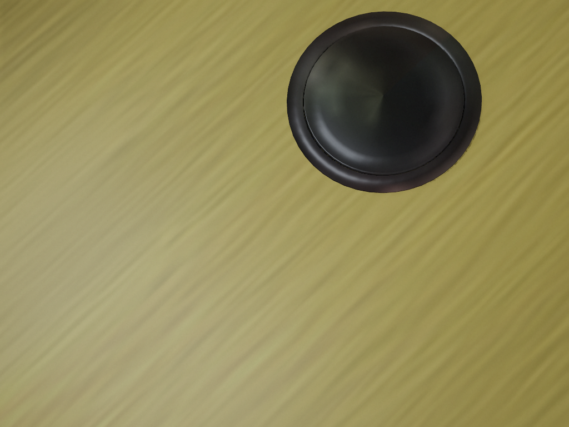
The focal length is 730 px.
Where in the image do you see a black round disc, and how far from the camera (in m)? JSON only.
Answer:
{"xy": [344, 108], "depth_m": 0.226}

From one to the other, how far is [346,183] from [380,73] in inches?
1.45

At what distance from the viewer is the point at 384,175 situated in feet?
0.73

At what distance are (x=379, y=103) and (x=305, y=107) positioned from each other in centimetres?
2.3

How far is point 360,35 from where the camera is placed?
9.16 inches

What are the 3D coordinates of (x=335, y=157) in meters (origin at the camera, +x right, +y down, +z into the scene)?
(0.016, -0.017, 0.224)

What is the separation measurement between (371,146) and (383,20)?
0.04m

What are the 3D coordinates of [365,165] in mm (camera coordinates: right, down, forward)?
(25, -15, 222)

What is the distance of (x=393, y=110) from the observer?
0.736 feet

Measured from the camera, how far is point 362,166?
22.2 cm

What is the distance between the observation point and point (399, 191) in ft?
0.73

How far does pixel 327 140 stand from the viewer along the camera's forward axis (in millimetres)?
225

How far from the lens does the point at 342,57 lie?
0.758ft

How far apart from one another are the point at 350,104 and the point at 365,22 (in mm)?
29

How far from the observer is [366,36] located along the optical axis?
0.762ft
